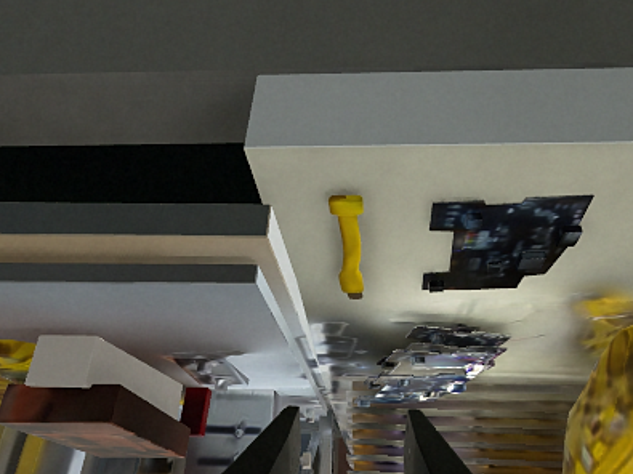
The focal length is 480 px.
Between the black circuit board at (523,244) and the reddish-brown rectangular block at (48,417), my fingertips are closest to the black circuit board.
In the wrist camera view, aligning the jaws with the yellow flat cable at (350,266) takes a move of 3 millimetres to the left and 7 millimetres up.
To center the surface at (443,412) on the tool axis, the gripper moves 53 millimetres to the right and 130 millimetres down.
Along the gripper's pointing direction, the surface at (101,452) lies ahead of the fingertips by 102 millimetres.
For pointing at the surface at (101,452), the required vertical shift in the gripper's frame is down.
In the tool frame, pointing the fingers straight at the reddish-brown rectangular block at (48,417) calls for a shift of 125 millimetres to the left and 54 millimetres down.
